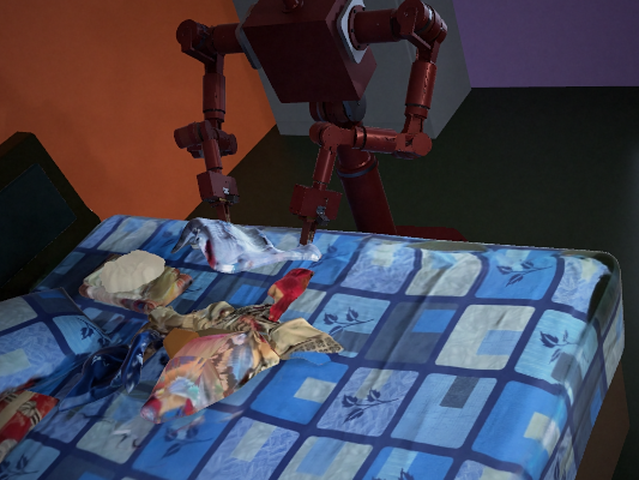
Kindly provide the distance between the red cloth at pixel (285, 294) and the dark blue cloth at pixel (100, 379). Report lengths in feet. 1.9 feet
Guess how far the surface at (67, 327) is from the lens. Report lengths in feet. 9.0 feet
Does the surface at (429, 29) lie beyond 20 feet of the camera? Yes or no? no
